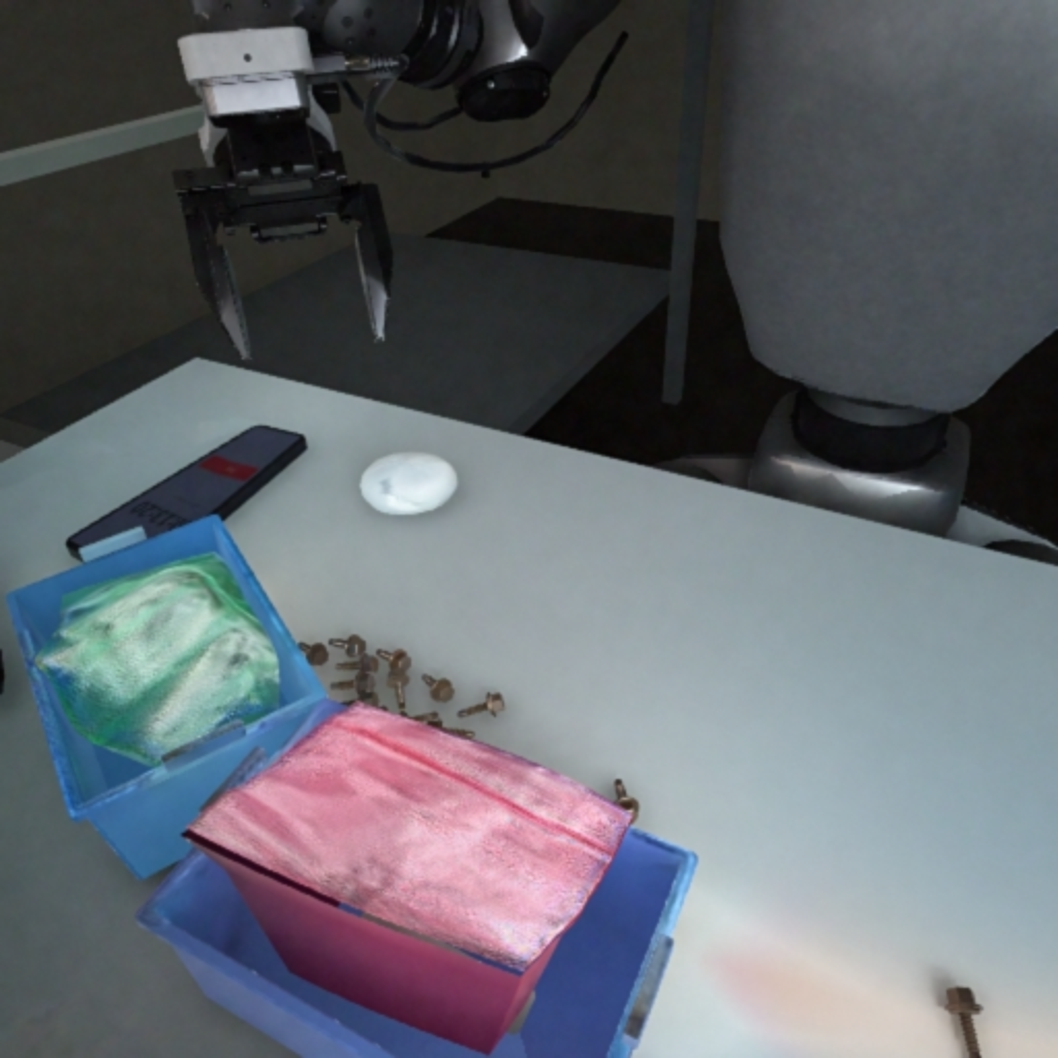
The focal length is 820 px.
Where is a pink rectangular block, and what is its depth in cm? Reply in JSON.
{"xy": [397, 846], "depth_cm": 23.7}
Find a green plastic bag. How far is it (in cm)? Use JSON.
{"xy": [203, 656], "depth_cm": 31.6}
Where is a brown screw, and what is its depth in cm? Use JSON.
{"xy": [957, 1003], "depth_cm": 25.2}
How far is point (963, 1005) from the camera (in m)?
0.251
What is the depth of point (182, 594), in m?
0.343
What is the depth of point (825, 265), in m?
0.419
